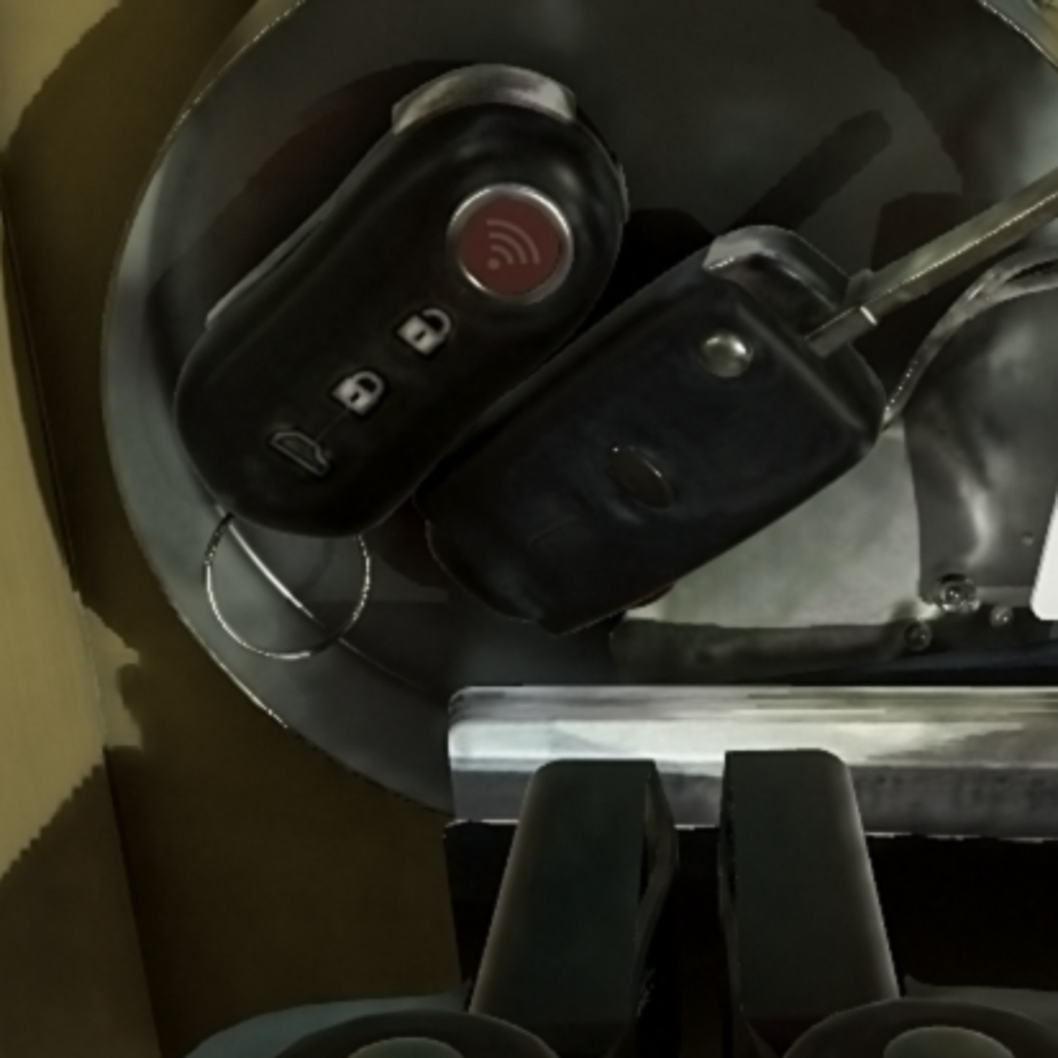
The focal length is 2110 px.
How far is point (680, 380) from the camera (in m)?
0.249
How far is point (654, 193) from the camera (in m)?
0.260
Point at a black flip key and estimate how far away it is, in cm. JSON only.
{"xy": [546, 490], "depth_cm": 26.1}
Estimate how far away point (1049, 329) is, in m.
0.263
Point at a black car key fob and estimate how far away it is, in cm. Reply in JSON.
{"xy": [344, 380], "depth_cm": 25.1}
